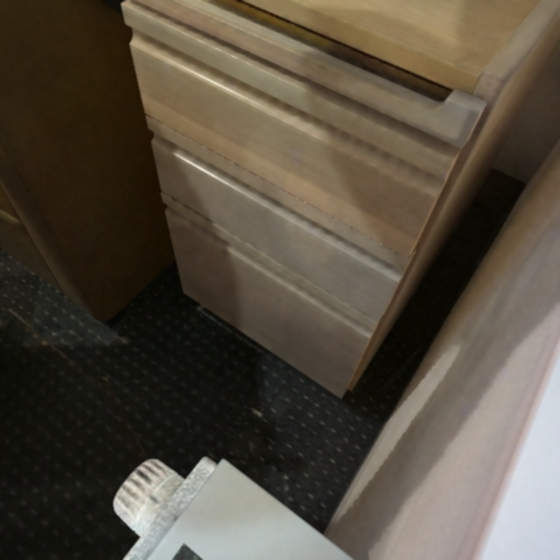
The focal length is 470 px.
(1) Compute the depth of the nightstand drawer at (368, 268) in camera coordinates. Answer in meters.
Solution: 0.557
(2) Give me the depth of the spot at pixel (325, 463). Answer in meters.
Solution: 0.892
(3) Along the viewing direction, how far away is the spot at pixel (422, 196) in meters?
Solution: 0.437
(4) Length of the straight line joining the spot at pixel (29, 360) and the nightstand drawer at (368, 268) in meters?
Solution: 0.776
